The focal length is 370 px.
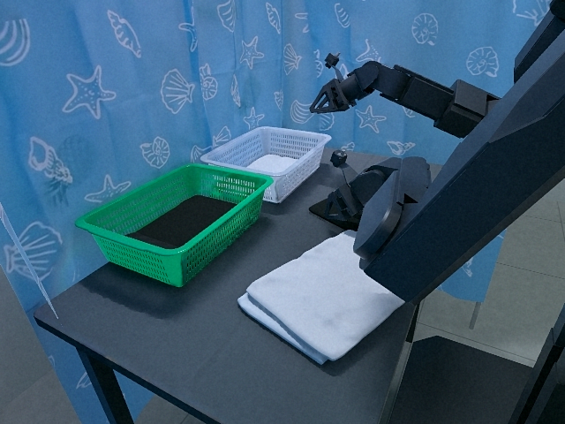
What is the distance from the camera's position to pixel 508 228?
2179mm

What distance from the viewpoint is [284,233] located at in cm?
84.9

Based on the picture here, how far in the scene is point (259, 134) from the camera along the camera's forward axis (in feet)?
3.957

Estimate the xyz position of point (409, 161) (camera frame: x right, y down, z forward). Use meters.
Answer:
(0.228, -0.092, 0.664)

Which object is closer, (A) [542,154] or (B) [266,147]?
(A) [542,154]

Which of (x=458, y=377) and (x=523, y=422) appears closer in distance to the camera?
(x=523, y=422)

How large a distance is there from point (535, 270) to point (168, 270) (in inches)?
74.42

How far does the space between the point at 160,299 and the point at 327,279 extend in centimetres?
30.7

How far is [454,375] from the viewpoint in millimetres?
1058

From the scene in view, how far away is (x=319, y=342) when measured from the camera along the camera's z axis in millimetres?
538

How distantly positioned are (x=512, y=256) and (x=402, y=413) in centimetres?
136.0

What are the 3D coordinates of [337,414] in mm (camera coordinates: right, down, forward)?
(71, 260, 473)

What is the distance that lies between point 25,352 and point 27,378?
0.372ft

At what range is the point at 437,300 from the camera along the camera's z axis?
167.8 centimetres

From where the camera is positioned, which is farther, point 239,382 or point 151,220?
point 151,220

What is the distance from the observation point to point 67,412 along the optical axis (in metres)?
1.269

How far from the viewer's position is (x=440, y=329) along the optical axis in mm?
1531

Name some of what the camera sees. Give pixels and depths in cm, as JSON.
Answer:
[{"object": "white plastic basket", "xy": [276, 187], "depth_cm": 92.6}, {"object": "green plastic basket", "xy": [177, 279], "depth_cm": 67.1}]
